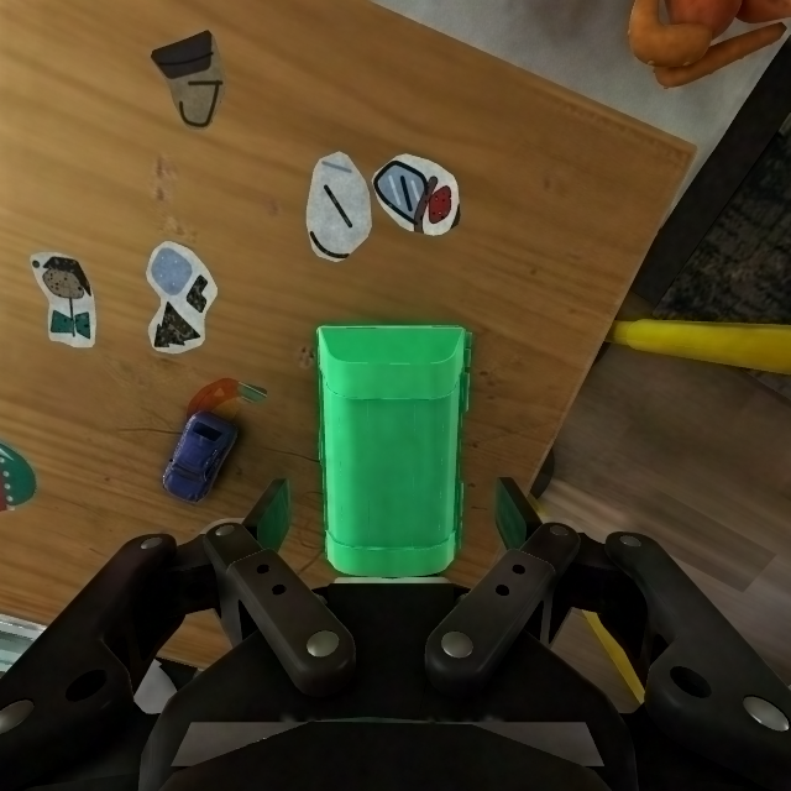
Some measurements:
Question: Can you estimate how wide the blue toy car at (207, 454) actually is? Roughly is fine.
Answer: 3 cm.

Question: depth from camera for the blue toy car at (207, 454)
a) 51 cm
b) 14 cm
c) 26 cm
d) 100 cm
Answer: c

